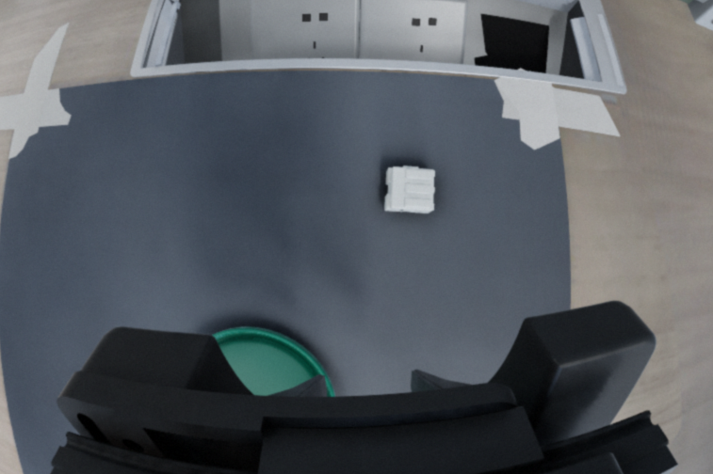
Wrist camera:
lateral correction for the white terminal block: right
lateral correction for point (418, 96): right
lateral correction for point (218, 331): left
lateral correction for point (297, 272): left
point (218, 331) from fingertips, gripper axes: left: 0.082 meters, down: 0.013 meters, forward: 0.043 meters
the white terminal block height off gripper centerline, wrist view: up: 0.059 meters
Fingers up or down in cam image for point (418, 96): up
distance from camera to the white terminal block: 0.197 meters
